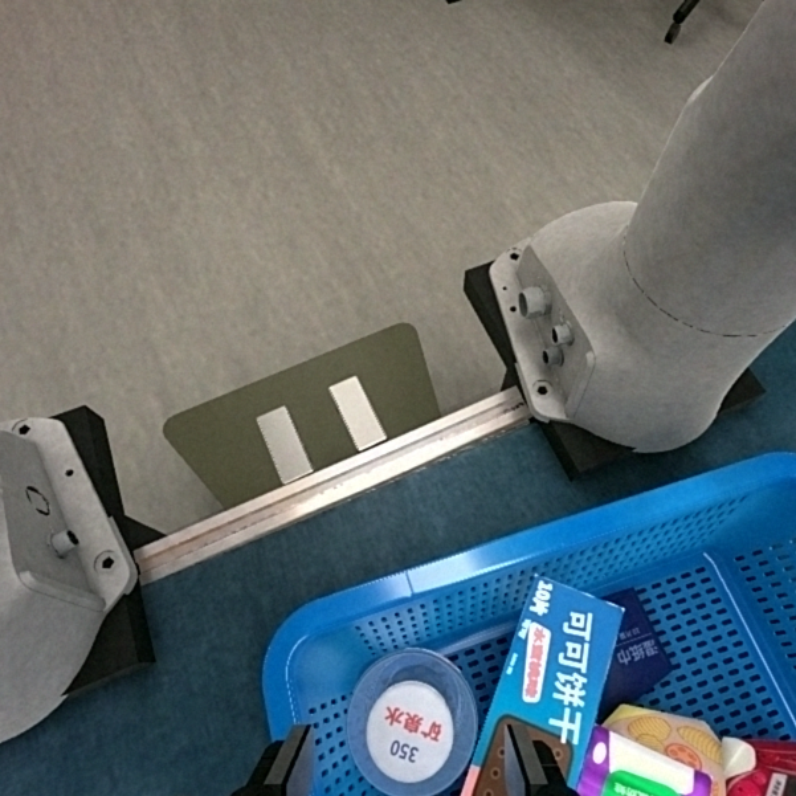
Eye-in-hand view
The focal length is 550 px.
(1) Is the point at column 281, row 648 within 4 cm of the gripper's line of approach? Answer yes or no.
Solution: no
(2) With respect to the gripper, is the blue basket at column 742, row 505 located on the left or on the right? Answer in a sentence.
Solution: To grasp the blue basket at column 742, row 505, the jaws have to slide right.
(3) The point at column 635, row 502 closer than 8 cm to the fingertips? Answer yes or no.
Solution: no
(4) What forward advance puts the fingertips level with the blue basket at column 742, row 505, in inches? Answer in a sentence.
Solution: The approach-axis offset between the TCP and the blue basket at column 742, row 505 is 6.0 in.
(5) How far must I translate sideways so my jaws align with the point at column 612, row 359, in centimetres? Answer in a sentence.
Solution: The lateral offset of the point at column 612, row 359 from the gripper fingertips is 12.7 cm to the right.
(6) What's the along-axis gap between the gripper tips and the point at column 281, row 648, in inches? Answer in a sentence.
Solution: Only counting the approach direction, the point at column 281, row 648 is forward of the fingertip plane by 3.7 in.
